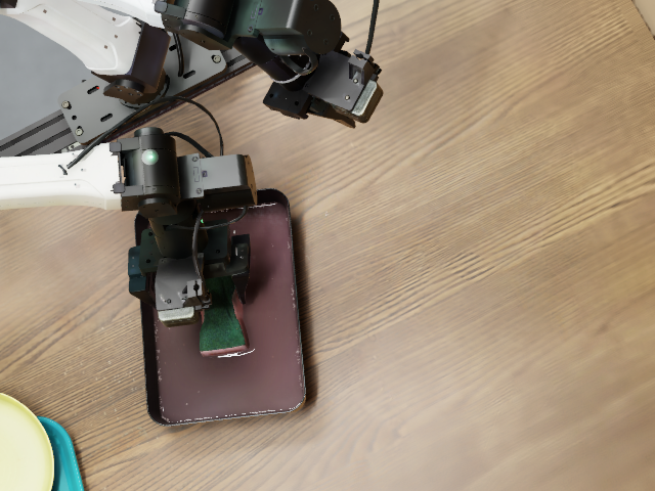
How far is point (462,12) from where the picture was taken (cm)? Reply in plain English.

About 249 centimetres.

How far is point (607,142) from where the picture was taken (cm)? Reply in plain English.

About 242 centimetres.

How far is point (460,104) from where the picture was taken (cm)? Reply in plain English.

About 246 centimetres.

